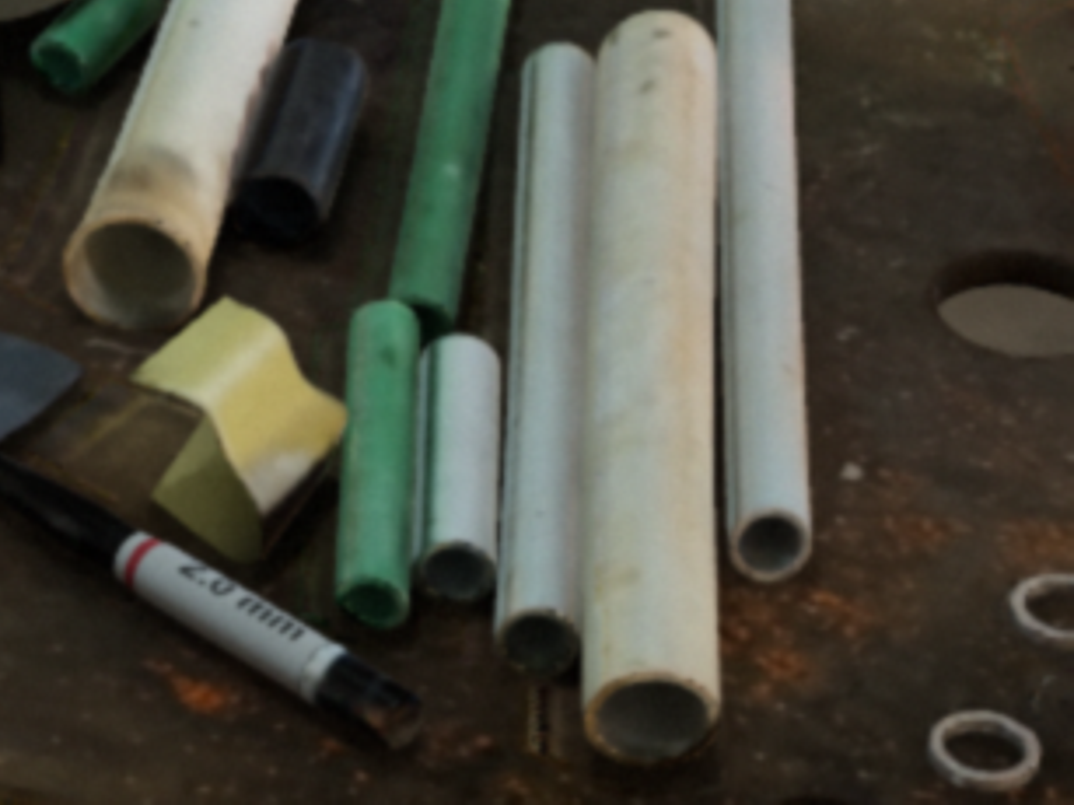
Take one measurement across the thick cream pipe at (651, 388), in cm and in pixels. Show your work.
Actual span ~ 3.3 cm
Opposite edges: (584, 388), (713, 388)
Apparent span = 713 - 584 = 129 px
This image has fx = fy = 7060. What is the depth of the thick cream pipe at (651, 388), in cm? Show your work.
Depth = focal length * actual span / apparent span = 7060 * 3.3 / 129 = 180.6 cm
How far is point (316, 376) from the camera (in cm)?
186.3
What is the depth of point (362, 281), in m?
1.902
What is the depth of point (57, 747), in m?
1.726
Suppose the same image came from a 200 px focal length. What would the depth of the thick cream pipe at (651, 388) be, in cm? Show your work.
Depth = focal length * actual span / apparent span = 200 * 3.3 / 129 = 5.1 cm
